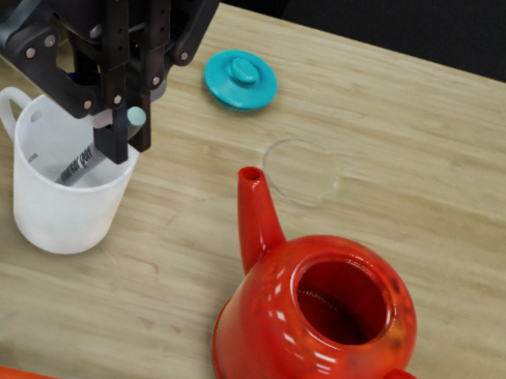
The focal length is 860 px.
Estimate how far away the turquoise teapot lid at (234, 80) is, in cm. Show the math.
Physical span ≈ 5.6 cm
Edge pixels: (204, 80), (276, 80)
Span in pixels = 276 − 204 = 72 px
Distance = focal length × physical span ÷ span in pixels = 860 × 5.6 ÷ 72 = 66.9 cm
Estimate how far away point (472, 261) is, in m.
0.60
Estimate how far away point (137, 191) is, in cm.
58.0
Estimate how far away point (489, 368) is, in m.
0.56
